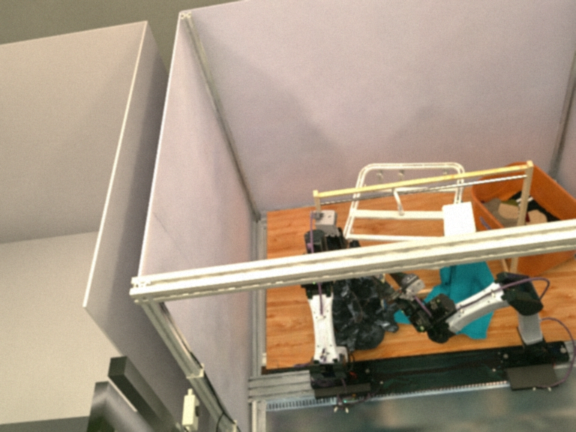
The estimated distance from the wooden rack at x=516, y=169 to point x=245, y=425 is 3.7 feet.
For point x=544, y=170 versus the wooden rack at x=516, y=169, closer to the camera is the wooden rack at x=516, y=169.
By my estimate, point x=297, y=227 is 8.3 feet from the camera.
The image puts point x=67, y=160 at a depth of 7.8 feet.
The estimated depth of point x=556, y=206 from the camera is 7.5 feet.
Point x=361, y=135 sits 7.7 feet from the camera.
Point x=245, y=425 is at a depth of 6.6 feet.
